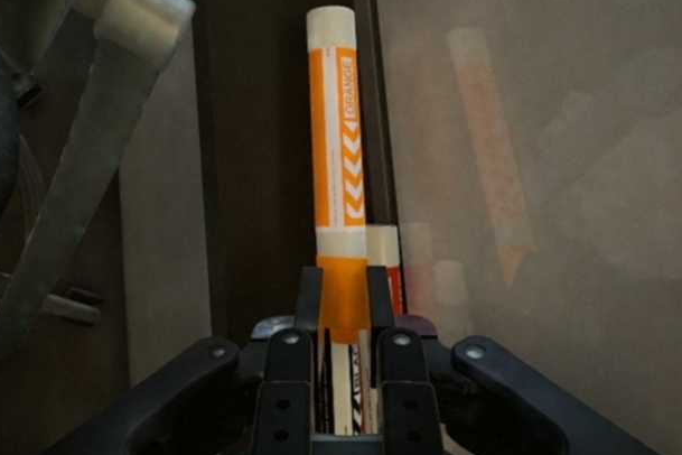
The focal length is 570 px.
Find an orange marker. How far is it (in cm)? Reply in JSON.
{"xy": [337, 70], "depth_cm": 20.9}
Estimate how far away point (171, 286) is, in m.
0.664
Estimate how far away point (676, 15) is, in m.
0.137
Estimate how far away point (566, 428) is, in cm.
12.2
